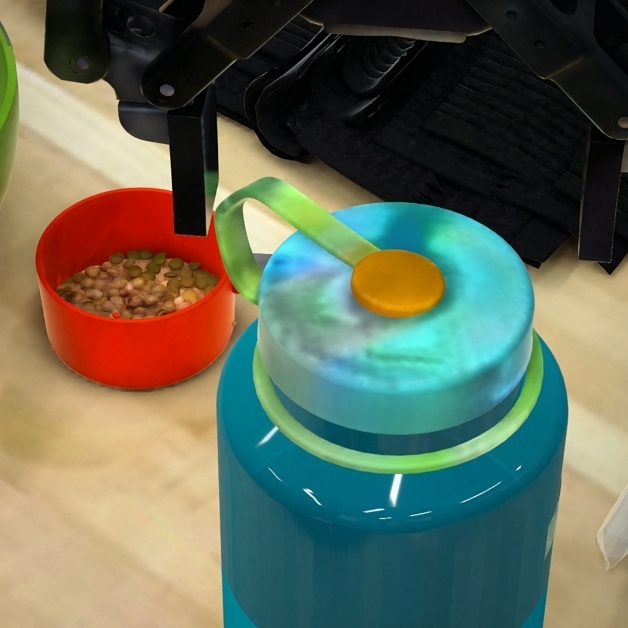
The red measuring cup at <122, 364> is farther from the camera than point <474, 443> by 26.0 cm.
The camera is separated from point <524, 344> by 53.7 cm.
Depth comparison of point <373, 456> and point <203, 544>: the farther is point <203, 544>.
